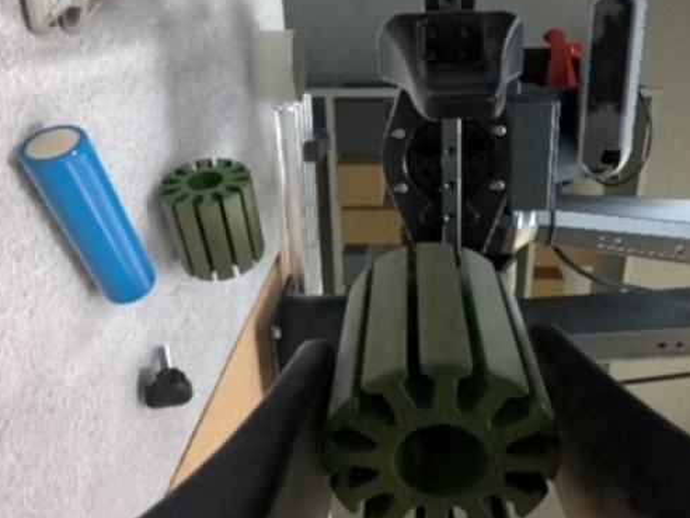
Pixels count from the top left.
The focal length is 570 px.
**Question:** Find out if the green ribbed cylinder at column 459, row 386 is farther than 5 centimeters from the camera
[1] No
[2] Yes
**Answer:** 2

**Question:** Judge whether the black knob screw at column 180, row 392 lies more than 14 centimeters away from the camera.
[1] Yes
[2] No
**Answer:** 1

**Question:** between the point at column 117, row 97 and the point at column 544, row 396 which is further from camera
[1] the point at column 117, row 97
[2] the point at column 544, row 396
**Answer:** 1

**Question:** Determine whether the point at column 264, row 472 or the point at column 184, row 298 is closer to the camera.
[1] the point at column 184, row 298
[2] the point at column 264, row 472
**Answer:** 2

**Question:** Find the depth of the point at column 101, row 343.
[1] 9.1 centimeters
[2] 14.1 centimeters
[3] 21.8 centimeters
**Answer:** 3

**Question:** Under 20 centimeters from the camera, the point at column 241, row 493?
[1] Yes
[2] No
**Answer:** 1

